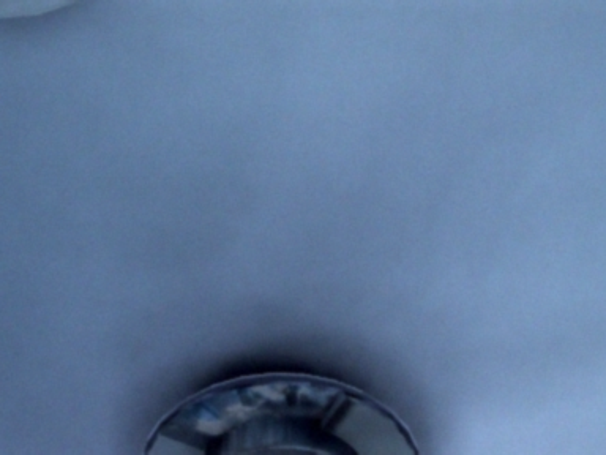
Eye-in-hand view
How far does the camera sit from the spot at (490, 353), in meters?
about 0.104m
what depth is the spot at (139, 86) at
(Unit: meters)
about 0.083m
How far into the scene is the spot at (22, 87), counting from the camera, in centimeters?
about 8.3cm
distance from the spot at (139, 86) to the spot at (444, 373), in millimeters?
about 48mm
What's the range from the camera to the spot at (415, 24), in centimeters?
about 8.0cm
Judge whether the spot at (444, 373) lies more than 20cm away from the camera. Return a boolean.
false
